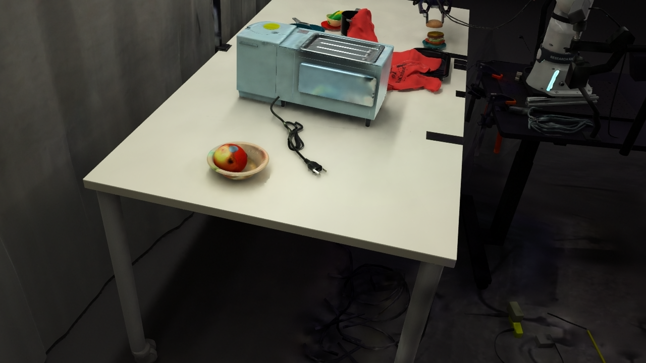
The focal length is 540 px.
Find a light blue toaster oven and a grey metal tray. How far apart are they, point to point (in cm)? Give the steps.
Light blue toaster oven: pixel (342, 82), depth ≈ 156.4 cm
Grey metal tray: pixel (338, 49), depth ≈ 161.1 cm
Gap in the image plane ≈ 11.0 cm
Depth gap = 161.1 - 156.4 = 4.7 cm
Total distance = sqrt(gap in the image plane^2 + depth gap^2) = sqrt(11.0^2 + 4.7^2) = 12.0 cm
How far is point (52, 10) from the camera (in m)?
1.469
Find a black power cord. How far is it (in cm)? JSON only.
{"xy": [312, 165], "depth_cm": 142.7}
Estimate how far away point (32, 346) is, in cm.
168.5
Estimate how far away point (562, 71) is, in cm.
184.2
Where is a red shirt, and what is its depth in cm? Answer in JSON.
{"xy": [401, 71], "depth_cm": 191.9}
